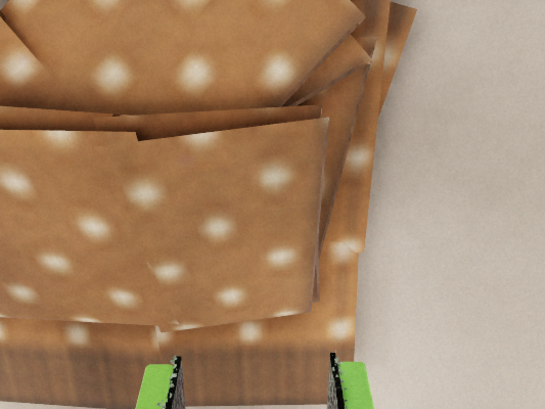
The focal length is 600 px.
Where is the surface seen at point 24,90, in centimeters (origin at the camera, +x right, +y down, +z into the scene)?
(-7.6, -3.5, 18.4)

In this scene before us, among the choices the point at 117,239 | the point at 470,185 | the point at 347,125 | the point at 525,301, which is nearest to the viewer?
the point at 117,239

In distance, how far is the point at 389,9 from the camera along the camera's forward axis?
0.629ft

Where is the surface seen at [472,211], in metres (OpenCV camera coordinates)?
(0.077, 0.003, 0.233)

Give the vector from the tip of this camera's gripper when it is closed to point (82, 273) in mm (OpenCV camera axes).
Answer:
(-58, -25, 39)

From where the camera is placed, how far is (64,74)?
18.3cm

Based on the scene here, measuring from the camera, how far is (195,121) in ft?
0.526

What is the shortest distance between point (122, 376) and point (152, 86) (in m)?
0.128

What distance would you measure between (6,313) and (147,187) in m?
0.094

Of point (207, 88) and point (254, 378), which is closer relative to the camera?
point (207, 88)

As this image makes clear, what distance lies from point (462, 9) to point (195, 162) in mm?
110

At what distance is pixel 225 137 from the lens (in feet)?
0.510

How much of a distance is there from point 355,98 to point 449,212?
0.067 meters

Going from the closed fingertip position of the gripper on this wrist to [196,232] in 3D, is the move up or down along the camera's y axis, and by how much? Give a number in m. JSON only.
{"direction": "up", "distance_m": 0.039}

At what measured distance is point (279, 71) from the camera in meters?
0.185

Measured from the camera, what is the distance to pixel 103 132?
152 mm

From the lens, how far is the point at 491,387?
268 mm

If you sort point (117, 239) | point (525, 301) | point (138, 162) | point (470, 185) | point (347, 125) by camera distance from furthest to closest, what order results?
point (525, 301), point (470, 185), point (347, 125), point (117, 239), point (138, 162)

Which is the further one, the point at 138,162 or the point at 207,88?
the point at 207,88

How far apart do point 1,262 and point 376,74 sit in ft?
0.450

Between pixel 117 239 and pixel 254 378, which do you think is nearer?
pixel 117 239

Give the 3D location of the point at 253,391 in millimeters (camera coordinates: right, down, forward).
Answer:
(-8, 78, 251)

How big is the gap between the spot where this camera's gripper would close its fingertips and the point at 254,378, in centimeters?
9.6

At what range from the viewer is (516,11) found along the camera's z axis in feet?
0.668

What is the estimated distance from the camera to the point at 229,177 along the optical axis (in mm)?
164

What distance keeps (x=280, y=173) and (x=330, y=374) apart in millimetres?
55

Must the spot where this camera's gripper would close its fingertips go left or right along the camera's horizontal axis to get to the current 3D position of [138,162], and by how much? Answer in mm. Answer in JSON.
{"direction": "left", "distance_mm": 31}
